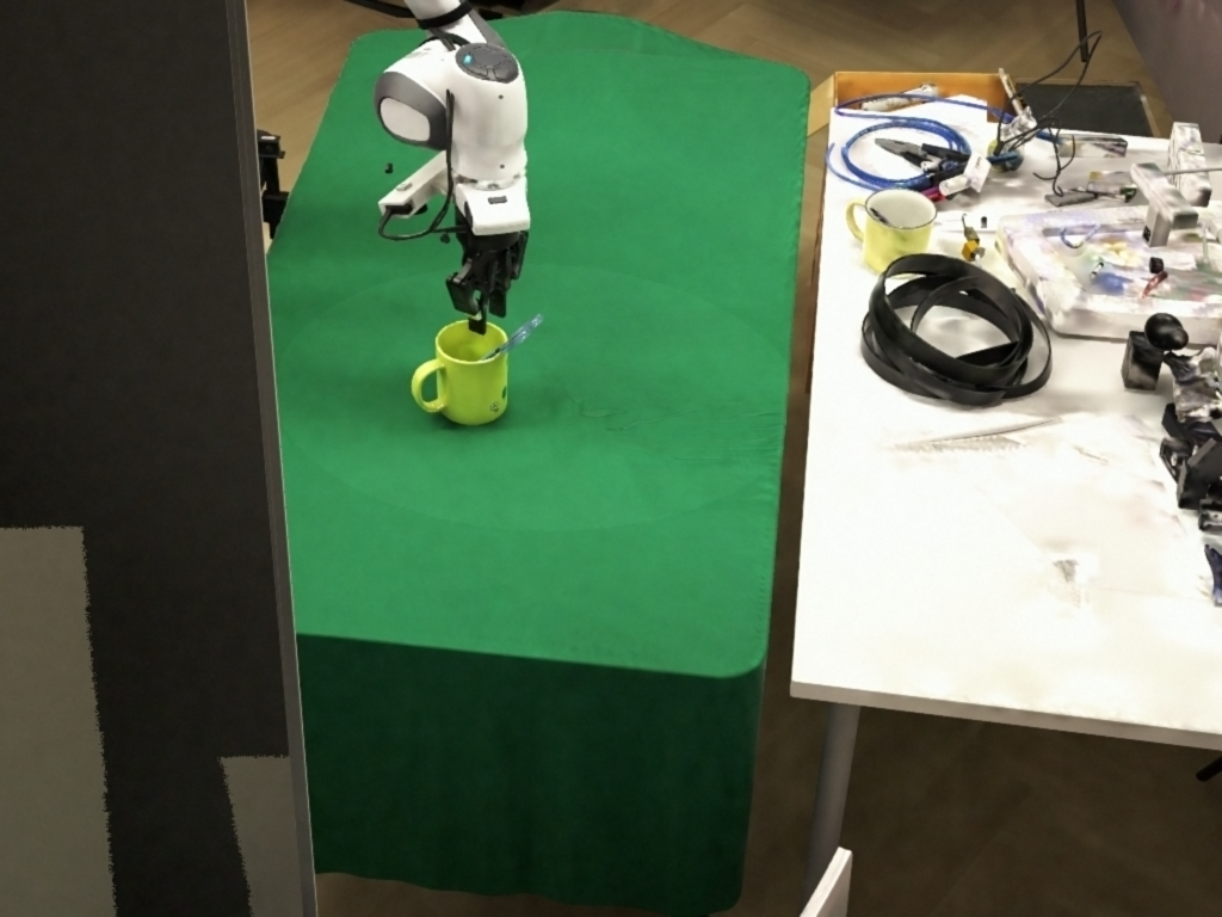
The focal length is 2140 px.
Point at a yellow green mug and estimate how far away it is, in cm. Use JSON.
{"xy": [468, 392], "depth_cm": 253.4}
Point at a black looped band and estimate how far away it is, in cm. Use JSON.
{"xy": [927, 352], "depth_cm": 264.3}
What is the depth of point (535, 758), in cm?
238.3
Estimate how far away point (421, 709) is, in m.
2.345
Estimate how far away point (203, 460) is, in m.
1.118
